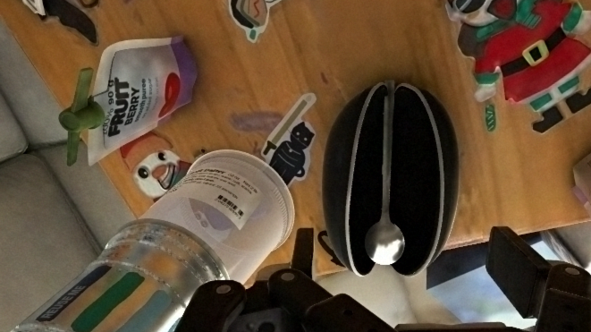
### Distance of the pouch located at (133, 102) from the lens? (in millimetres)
262 mm

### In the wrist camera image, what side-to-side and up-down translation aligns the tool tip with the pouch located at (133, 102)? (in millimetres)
Left: 164 mm, up: 48 mm

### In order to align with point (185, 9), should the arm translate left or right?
Left

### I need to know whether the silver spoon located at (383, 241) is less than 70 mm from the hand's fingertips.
No

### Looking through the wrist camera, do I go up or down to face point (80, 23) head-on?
Up

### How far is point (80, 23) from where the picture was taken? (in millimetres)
322 mm

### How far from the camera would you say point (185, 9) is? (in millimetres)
300 mm

